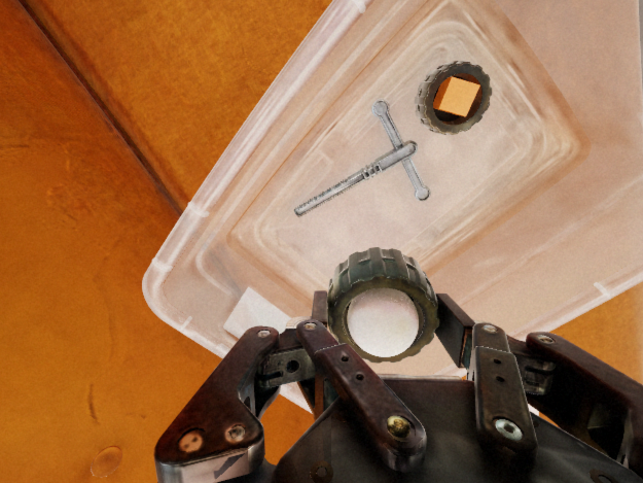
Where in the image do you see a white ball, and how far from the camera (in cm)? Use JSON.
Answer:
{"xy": [382, 312], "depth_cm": 13.5}

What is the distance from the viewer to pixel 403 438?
6.5cm

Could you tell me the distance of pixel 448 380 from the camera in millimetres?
92

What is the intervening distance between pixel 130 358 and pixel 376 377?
0.285 meters

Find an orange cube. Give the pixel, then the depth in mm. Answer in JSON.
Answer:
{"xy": [456, 102], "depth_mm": 245}

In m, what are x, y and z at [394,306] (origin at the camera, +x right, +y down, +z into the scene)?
(0.035, 0.031, 0.136)

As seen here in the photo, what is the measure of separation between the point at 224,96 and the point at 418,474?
33.3cm

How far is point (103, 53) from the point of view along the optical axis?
0.972ft

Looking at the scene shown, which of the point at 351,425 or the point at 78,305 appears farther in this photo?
the point at 78,305

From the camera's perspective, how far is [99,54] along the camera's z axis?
0.976ft

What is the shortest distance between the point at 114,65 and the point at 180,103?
75 mm

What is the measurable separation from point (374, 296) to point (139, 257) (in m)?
0.268

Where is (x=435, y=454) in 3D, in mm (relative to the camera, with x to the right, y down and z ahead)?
(27, 50, 67)

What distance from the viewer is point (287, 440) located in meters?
0.424

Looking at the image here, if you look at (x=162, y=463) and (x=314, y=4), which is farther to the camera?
(x=314, y=4)

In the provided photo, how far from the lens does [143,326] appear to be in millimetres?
290

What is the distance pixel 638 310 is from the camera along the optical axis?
41.8 centimetres

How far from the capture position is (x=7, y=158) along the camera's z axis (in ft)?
0.718

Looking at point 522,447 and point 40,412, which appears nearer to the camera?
point 522,447
